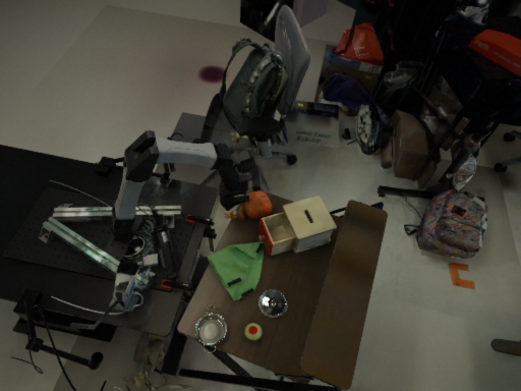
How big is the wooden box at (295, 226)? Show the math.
True size ≈ 27.2 cm
Edges: (258, 239), (330, 216)
Size in pixels = √((330 − 258)² + (239 − 216)²) = 76 px
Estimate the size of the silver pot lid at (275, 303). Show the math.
True size ≈ 10.0 cm
Edges: (258, 303), (287, 303)
Size in pixels = 287 − 258 = 29 px
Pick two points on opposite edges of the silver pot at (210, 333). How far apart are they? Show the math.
True size ≈ 9.8 cm
Edges: (201, 342), (221, 317)
Size in pixels = √((221 − 201)² + (342 − 317)²) = 32 px
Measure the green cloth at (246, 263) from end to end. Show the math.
True size ≈ 18.3 cm
Edges: (219, 279), (263, 254)
Size in pixels = √((263 − 219)² + (279 − 254)²) = 51 px
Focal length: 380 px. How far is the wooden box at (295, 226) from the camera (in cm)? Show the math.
Distance from the camera = focal length × true size ÷ size in pixels = 380 × 27.2 ÷ 76 = 136.0 cm
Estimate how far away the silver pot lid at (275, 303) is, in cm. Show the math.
Distance from the camera = focal length × true size ÷ size in pixels = 380 × 10.0 ÷ 29 = 131.0 cm
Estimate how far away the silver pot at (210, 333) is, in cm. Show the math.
Distance from the camera = focal length × true size ÷ size in pixels = 380 × 9.8 ÷ 32 = 116.4 cm
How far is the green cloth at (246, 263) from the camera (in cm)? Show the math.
Distance from the camera = focal length × true size ÷ size in pixels = 380 × 18.3 ÷ 51 = 136.4 cm
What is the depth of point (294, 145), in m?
2.719
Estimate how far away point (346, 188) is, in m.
2.514
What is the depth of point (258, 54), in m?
1.861
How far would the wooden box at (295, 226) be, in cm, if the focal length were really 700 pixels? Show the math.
Distance from the camera = focal length × true size ÷ size in pixels = 700 × 27.2 ÷ 76 = 250.5 cm
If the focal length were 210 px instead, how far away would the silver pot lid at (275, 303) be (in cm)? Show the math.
Distance from the camera = focal length × true size ÷ size in pixels = 210 × 10.0 ÷ 29 = 72.4 cm
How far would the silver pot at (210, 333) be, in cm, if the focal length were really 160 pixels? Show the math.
Distance from the camera = focal length × true size ÷ size in pixels = 160 × 9.8 ÷ 32 = 49.0 cm
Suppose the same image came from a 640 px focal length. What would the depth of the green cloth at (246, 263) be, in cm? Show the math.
Distance from the camera = focal length × true size ÷ size in pixels = 640 × 18.3 ÷ 51 = 229.6 cm
